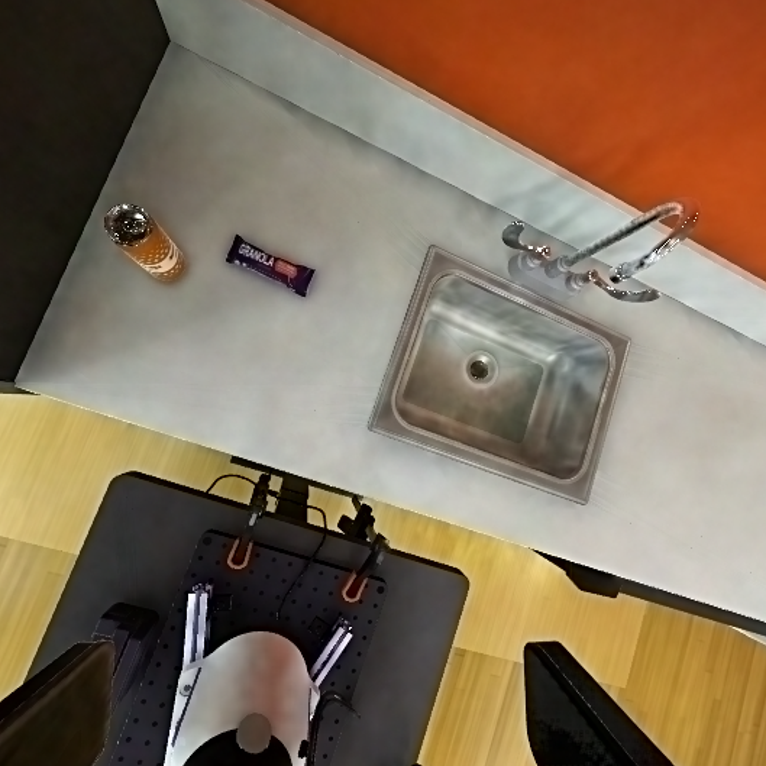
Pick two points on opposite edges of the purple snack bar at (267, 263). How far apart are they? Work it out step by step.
Physical span ≈ 13.6 cm
Endpoints: (230, 247), (309, 283)
Apparent span = √((309 - 230)² + (283 - 247)²) = 87 px
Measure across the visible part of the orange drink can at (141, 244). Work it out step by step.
Physical span ≈ 5.4 cm
Endpoints: (130, 256), (159, 227)
Apparent span = √((159 - 130)² + (256 - 227)²) = 41 px
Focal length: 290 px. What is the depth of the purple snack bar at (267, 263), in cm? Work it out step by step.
Distance = focal length × physical span / apparent span = 290 × 13.6 / 87 = 45.3 cm
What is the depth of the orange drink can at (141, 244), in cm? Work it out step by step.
Distance = focal length × physical span / apparent span = 290 × 5.4 / 41 = 38.2 cm
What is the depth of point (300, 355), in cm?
49.1
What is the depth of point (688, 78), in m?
0.334
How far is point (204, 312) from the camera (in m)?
0.467
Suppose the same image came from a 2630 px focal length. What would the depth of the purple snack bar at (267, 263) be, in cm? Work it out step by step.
Distance = focal length × physical span / apparent span = 2630 × 13.6 / 87 = 411.1 cm
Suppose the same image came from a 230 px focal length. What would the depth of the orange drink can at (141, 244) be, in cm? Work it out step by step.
Distance = focal length × physical span / apparent span = 230 × 5.4 / 41 = 30.3 cm
